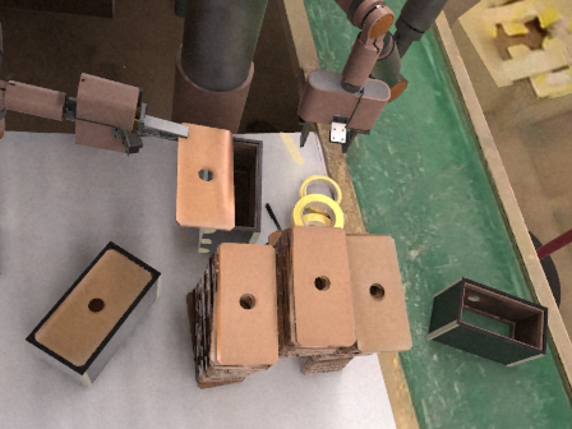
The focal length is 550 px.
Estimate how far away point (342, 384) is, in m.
1.143
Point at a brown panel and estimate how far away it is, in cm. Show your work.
Location: (207, 206)
Edges: (176, 176), (233, 176)
Apparent span = 233 - 176 = 57 px
Real span ~ 9.3 cm
Distance = focal length * real span / apparent span = 550 * 9.3 / 57 = 89.7 cm
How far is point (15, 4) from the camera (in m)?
2.094
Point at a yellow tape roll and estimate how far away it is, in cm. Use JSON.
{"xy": [323, 179], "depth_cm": 130.1}
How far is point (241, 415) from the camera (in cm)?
106.3
